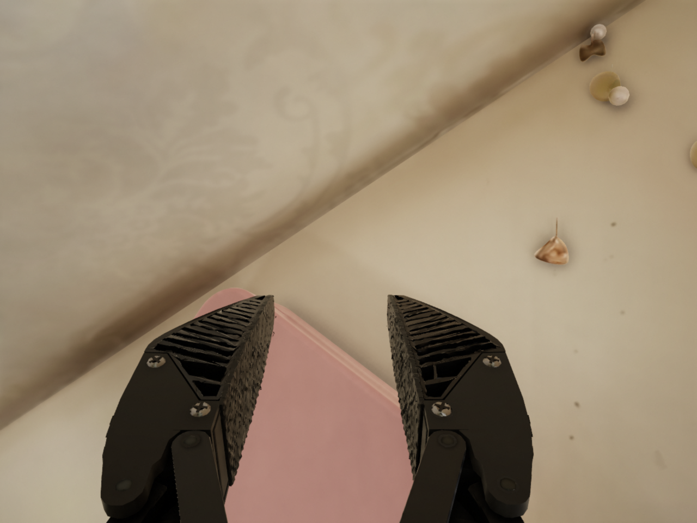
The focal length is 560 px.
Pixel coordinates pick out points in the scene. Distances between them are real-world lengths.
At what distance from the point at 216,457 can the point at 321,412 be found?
0.121m

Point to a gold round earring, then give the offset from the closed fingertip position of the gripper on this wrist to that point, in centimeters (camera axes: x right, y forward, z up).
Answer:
(598, 82), offset (13.8, 9.3, 10.9)

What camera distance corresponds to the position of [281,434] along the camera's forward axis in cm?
25.2

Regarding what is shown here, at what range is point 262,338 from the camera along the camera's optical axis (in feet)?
0.583

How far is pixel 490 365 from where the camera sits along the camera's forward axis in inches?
5.68

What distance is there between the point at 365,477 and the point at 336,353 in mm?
64

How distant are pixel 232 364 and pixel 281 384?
12.0 centimetres

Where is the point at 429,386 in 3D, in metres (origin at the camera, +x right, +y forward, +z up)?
(0.020, 0.138, -0.031)

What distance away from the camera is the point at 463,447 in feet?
0.390

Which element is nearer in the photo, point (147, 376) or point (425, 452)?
point (425, 452)

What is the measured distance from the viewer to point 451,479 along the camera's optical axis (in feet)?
0.364

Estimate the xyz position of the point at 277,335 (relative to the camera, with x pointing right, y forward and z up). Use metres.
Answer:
(-0.035, 0.272, -0.036)

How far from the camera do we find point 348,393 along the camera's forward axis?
244 mm

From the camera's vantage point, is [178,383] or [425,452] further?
[178,383]

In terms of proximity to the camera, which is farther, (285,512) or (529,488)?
(285,512)

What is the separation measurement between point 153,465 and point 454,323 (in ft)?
0.299

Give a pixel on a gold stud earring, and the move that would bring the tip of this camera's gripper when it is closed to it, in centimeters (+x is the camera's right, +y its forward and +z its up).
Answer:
(551, 254), offset (10.5, 7.1, 1.8)

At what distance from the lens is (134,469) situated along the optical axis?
4.46 inches

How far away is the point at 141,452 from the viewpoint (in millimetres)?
117
